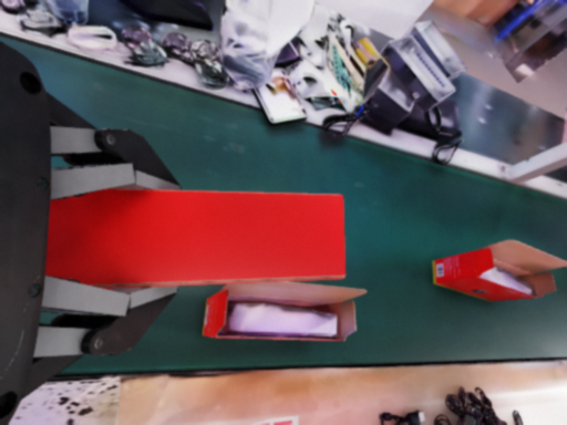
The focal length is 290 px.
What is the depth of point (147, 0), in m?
0.477
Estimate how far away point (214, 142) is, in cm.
45.2
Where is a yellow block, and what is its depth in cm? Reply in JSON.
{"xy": [366, 51], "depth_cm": 64.4}
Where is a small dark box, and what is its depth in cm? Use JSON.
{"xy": [379, 104], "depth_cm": 57.8}
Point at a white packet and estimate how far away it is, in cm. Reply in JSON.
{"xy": [298, 324], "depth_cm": 32.7}
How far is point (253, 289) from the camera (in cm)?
28.4
